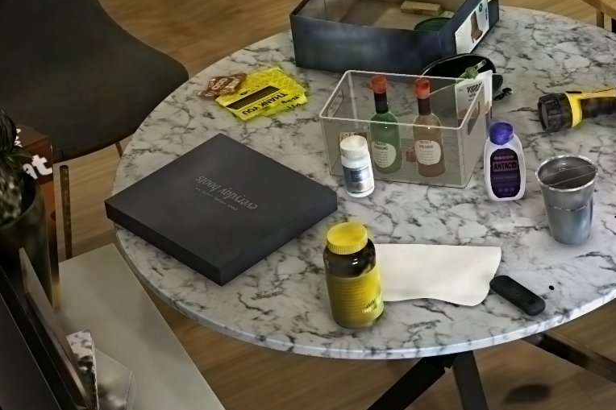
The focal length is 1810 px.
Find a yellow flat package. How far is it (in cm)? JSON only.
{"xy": [269, 94], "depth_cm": 337.1}
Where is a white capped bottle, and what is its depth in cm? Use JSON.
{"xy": [360, 172], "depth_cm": 304.5}
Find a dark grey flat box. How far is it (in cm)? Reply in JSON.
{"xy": [205, 213], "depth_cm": 301.9}
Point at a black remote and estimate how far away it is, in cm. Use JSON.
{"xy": [511, 287], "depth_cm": 280.9}
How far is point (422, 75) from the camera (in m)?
3.262
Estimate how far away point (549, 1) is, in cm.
499.4
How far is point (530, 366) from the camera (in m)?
3.764
